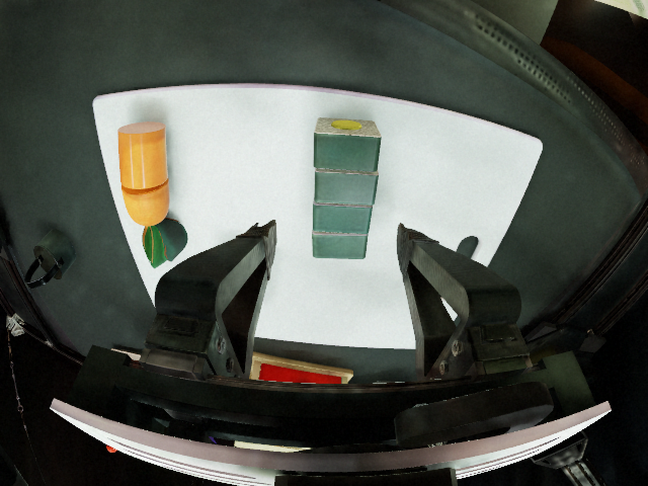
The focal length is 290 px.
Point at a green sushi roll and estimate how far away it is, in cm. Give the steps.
Pixel: (344, 149)
Endpoints: (313, 142), (380, 146)
Apparent size = √((380 − 313)² + (146 − 142)²) = 67 px
Physical size ≈ 3.6 cm
Depth = focal length × physical size / apparent size = 290 × 3.6 / 67 = 15.6 cm
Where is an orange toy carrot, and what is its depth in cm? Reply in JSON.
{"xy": [160, 237], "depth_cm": 21.6}
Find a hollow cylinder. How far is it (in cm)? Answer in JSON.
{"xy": [59, 250], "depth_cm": 24.3}
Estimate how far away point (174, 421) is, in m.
0.061
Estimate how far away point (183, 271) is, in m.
0.080
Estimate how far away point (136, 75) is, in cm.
15.8
